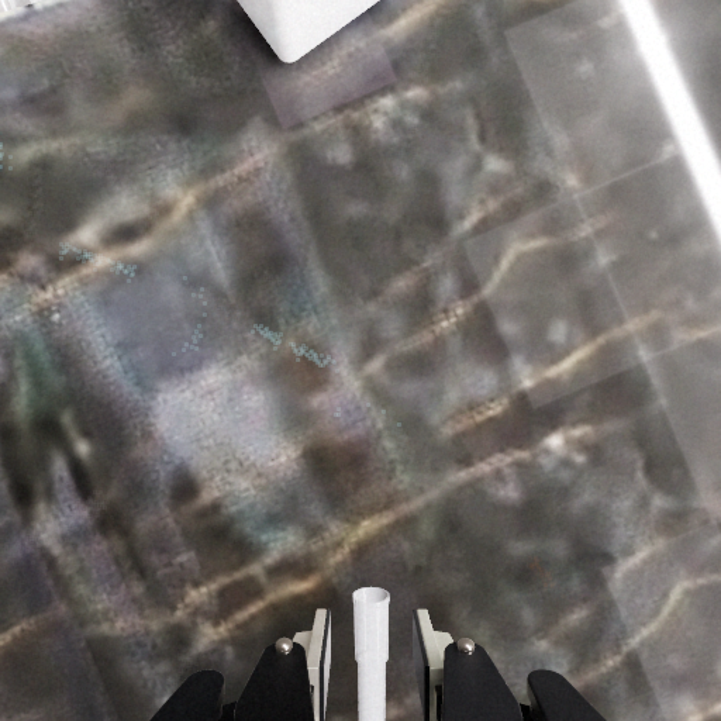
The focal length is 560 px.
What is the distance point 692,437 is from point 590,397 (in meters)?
0.043

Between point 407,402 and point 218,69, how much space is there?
0.149 meters

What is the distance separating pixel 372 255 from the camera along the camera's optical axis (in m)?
0.218

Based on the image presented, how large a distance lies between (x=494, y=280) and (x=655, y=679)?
0.553 feet

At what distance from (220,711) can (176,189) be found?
0.177 m

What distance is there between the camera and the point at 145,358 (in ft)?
0.714

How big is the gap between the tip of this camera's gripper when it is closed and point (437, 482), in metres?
0.060

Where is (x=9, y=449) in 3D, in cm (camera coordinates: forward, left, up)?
(21.8, 13.7, -3.5)

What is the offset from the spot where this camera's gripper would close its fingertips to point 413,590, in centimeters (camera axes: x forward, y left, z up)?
(2.2, -1.7, 0.6)

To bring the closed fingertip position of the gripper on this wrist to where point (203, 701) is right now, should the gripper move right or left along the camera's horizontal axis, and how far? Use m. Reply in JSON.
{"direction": "left", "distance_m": 0.042}

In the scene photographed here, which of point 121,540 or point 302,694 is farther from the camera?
point 121,540

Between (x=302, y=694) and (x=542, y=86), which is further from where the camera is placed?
(x=542, y=86)

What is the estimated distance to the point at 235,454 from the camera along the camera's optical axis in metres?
0.218

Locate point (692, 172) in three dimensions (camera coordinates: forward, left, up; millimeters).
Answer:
(218, -130, 74)

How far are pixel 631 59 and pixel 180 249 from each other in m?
0.192

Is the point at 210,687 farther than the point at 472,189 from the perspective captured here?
No

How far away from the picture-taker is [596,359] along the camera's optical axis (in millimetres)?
218

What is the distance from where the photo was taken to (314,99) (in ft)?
0.715

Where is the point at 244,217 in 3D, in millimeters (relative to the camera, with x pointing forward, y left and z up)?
(218, 45, 56)

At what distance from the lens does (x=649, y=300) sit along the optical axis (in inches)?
8.60

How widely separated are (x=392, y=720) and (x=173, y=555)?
10.7cm

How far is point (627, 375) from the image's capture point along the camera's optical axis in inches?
8.60

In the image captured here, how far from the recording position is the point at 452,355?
8.59 inches

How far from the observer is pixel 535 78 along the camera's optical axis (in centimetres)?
21.8

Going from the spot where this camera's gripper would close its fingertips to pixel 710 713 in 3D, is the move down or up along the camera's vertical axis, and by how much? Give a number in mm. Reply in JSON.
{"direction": "down", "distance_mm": 42}
